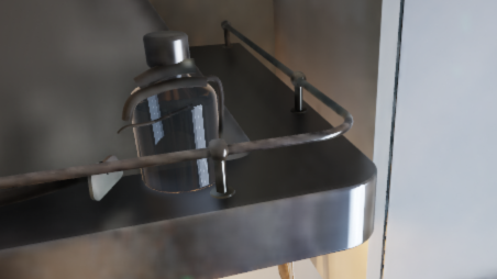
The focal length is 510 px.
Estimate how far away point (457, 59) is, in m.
0.502
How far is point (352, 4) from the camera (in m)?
0.501
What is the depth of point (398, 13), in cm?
45.6
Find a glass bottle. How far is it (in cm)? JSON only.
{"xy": [167, 107], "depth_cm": 29.7}
